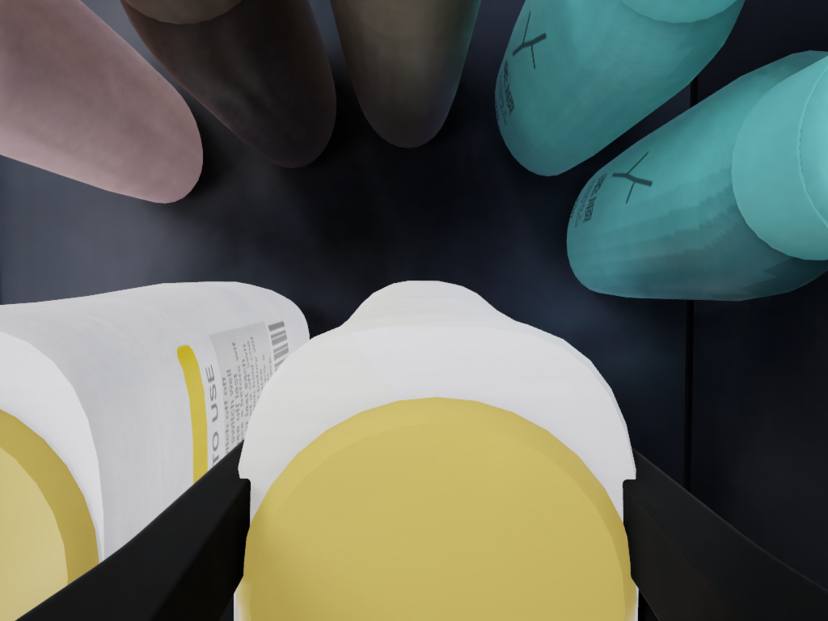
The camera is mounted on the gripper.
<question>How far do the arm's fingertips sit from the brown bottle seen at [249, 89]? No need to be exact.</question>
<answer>roughly 5 inches</answer>
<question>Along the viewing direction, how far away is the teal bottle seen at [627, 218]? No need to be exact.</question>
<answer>roughly 8 inches</answer>
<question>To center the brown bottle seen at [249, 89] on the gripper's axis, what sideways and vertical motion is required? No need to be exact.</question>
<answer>left by 2 inches / up by 1 inch</answer>
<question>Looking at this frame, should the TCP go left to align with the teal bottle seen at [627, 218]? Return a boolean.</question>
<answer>false</answer>
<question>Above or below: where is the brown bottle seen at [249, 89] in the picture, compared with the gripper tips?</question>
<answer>above</answer>
